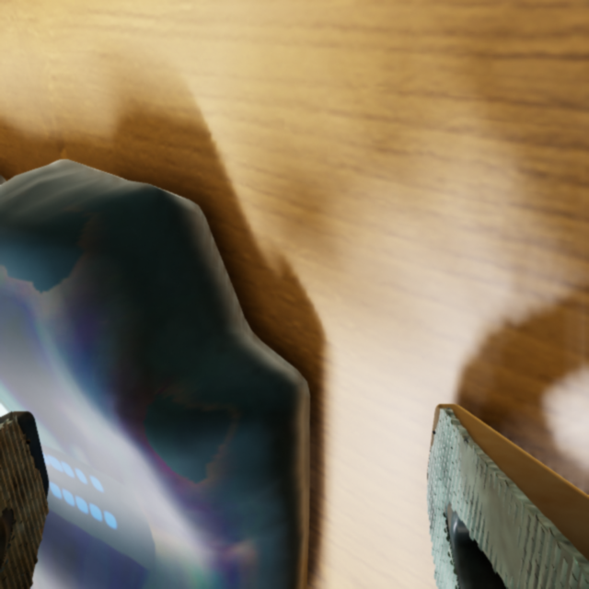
Is point (502, 525) or is point (397, 520) the farther one from the camera? Point (397, 520).
Hey, which is nearer the camera, point (236, 210) or point (556, 156)? Point (556, 156).
Point (502, 525) and point (1, 281): distance? A rough figure will do. 8 cm.
Which is nearer to us in this shot, point (361, 453) or point (584, 185)? Point (584, 185).
21 cm: is point (1, 281) farther than that from the camera? True or false? False.
Say how far point (397, 520) is from point (584, 185). A rough figure will do. 6 cm.
How far apart, point to point, are point (236, 210) and point (361, 453)? A rough figure will do. 5 cm.
